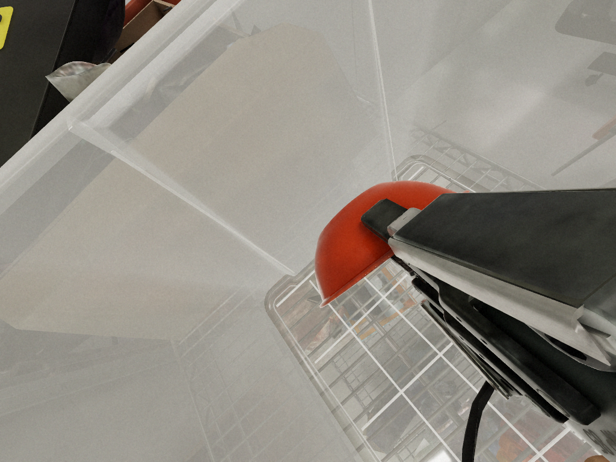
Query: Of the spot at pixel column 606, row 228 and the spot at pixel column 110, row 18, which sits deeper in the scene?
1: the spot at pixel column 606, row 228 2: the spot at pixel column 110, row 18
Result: 2
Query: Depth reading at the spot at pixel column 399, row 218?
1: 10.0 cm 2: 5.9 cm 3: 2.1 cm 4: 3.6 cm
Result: 1
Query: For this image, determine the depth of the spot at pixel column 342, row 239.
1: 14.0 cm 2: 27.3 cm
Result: 1
